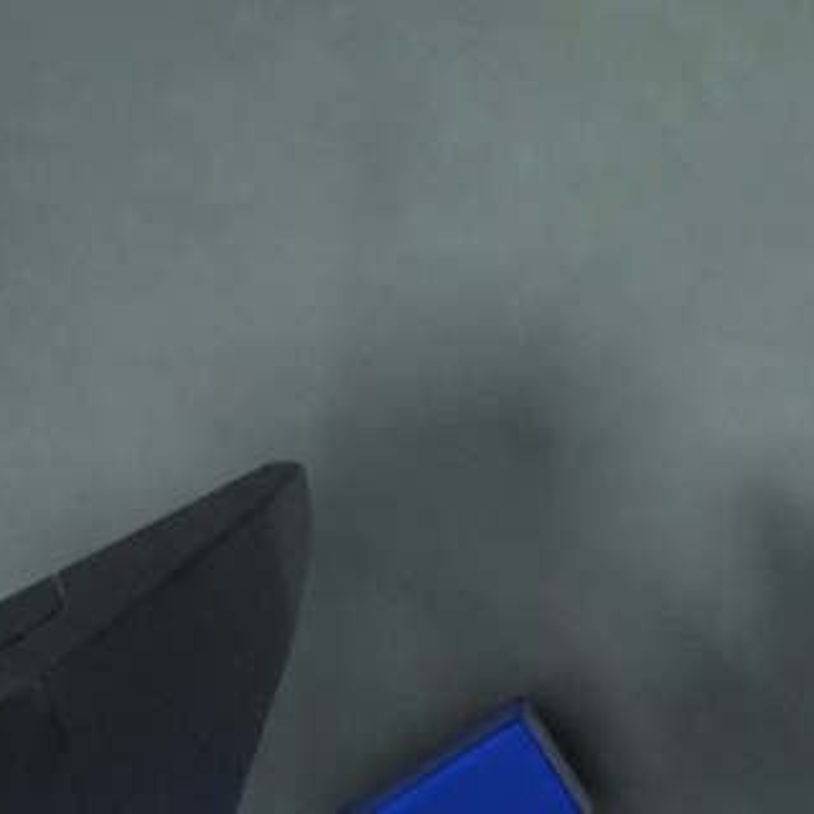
Relative to the gripper's fingertips, the surface at [377, 672] is positioned 3.8 centimetres to the left, 6.4 centimetres down and 4.5 centimetres forward.
For the tool tip to get to the surface at [319, 647], move it 4.9 centimetres to the left, 6.0 centimetres down and 4.7 centimetres forward.
